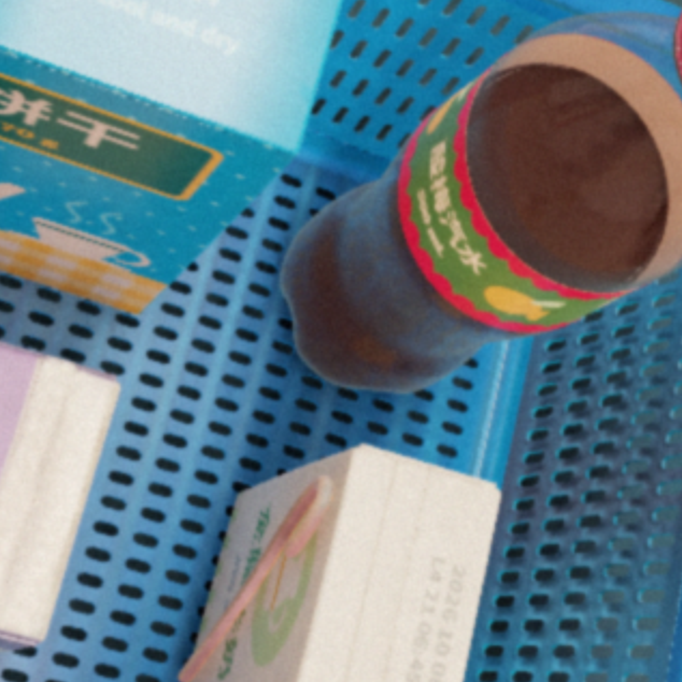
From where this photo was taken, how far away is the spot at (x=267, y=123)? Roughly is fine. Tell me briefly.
33 centimeters.
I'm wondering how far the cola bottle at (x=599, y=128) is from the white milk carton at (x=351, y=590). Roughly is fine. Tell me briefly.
Estimated: 13 centimeters.
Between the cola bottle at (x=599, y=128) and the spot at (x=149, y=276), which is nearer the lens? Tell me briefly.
The closer one is the cola bottle at (x=599, y=128).
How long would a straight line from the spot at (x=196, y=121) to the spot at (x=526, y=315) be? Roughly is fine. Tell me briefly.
About 10 centimeters, straight-line.
